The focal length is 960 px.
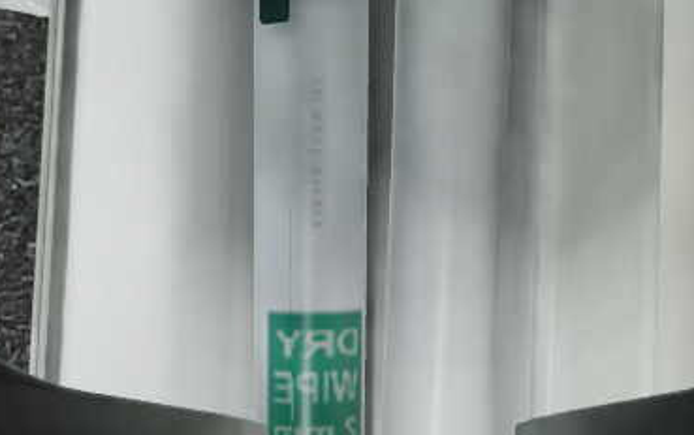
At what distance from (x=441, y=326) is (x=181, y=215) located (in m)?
0.044

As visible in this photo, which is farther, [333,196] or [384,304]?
[384,304]

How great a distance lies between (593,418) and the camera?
0.231ft

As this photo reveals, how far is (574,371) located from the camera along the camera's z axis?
0.497 feet

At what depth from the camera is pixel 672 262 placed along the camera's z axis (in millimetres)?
527

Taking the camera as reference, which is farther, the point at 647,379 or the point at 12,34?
the point at 12,34

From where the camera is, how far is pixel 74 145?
142 mm

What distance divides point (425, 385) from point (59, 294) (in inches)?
2.24

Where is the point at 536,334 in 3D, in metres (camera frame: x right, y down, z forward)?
(0.030, 0.019, 0.152)

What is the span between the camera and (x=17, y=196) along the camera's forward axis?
77.5 cm

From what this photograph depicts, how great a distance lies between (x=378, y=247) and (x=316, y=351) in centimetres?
3.0

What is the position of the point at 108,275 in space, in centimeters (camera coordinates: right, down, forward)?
(-3.5, 0.9, 14.4)

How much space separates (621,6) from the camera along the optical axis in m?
0.158

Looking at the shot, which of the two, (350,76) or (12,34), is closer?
(350,76)

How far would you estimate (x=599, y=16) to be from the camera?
15.6cm

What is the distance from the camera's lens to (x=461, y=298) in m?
0.152
